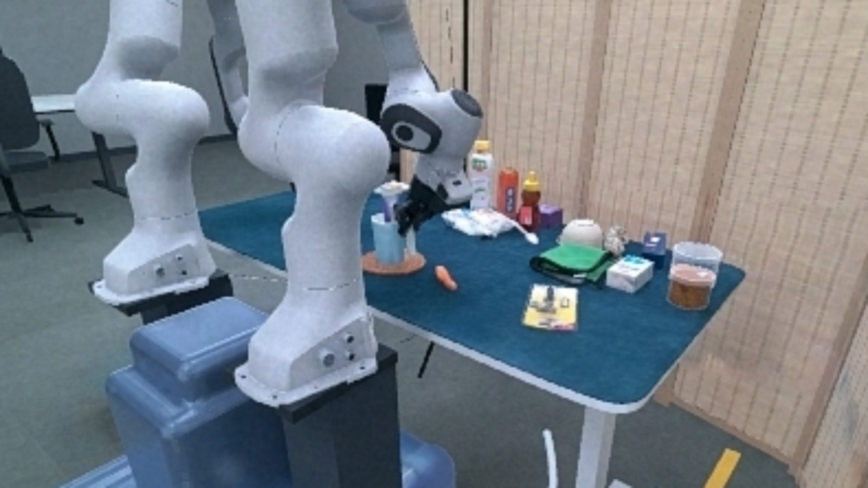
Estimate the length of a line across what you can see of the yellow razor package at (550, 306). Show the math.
Physical size: about 10.4 cm
Endpoints: (525, 304), (577, 309)
Size in the image = sqrt((577 - 525)^2 + (309 - 304)^2) = 52 px
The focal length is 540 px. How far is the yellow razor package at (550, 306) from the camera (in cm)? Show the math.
Depth = focal length * physical size / size in the image = 540 * 10.4 / 52 = 108.0 cm
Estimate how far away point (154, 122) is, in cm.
95.4
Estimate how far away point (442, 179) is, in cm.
103.6
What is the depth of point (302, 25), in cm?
63.9
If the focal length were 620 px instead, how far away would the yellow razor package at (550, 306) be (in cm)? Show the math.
Depth = focal length * physical size / size in the image = 620 * 10.4 / 52 = 124.0 cm
